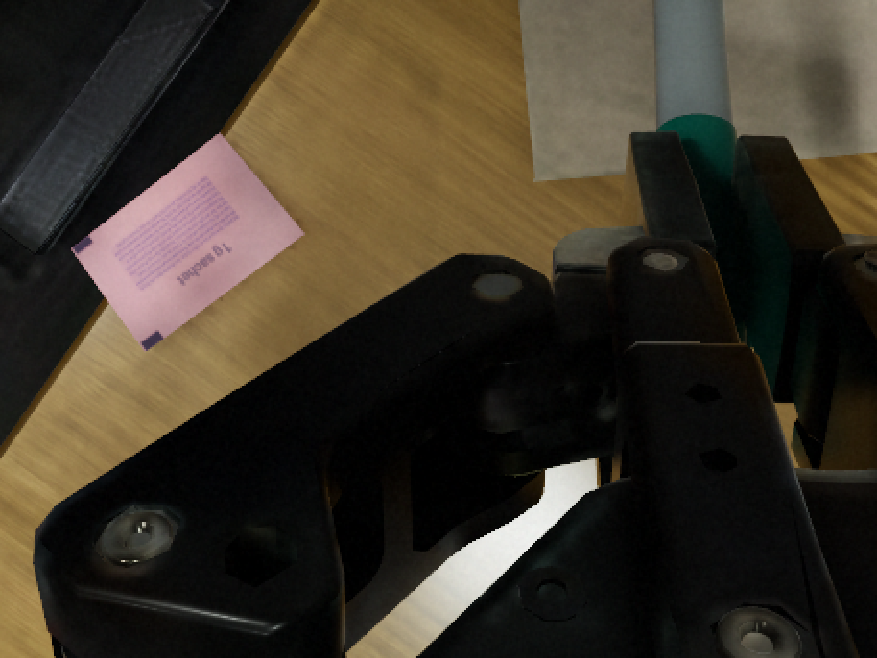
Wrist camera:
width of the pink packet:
4 centimeters
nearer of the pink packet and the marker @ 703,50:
the marker
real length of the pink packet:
5 centimeters
